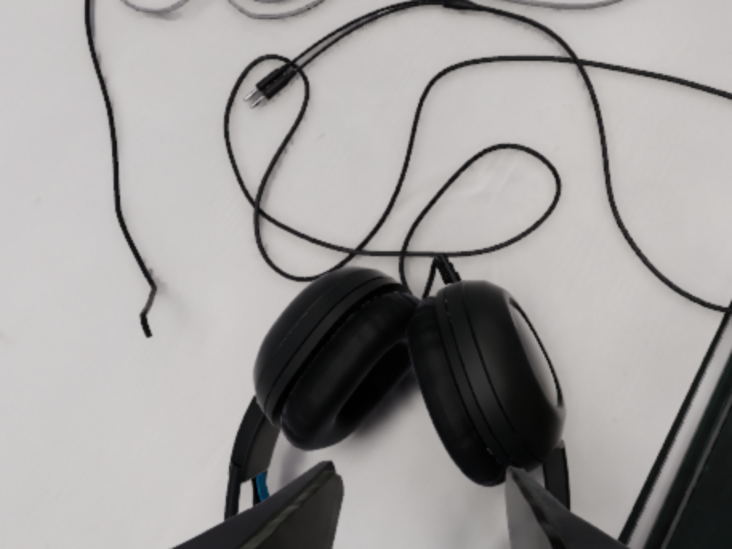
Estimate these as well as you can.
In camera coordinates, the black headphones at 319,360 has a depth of 0.225 m.
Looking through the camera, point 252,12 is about 0.443 m away.
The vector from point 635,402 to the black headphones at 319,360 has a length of 0.190 m.
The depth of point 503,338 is 0.203 m.
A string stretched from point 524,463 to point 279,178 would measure 0.268 m.
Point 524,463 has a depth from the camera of 0.200 m.
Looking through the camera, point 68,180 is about 0.432 m away.
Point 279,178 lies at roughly 0.381 m from the camera.
